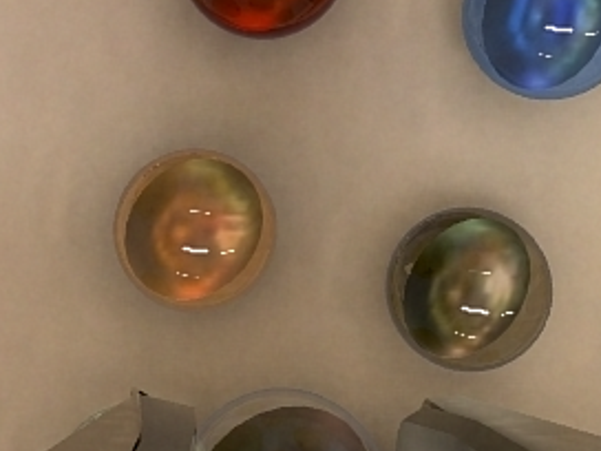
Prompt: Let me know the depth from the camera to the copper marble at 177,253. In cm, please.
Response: 10.8 centimeters

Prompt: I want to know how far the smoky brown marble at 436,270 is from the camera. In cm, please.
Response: 11.3 centimeters

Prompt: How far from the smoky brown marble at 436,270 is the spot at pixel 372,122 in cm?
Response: 1.5 centimeters

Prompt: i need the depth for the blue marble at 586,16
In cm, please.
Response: 10.5 centimeters

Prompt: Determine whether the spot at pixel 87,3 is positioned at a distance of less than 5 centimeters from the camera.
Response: no

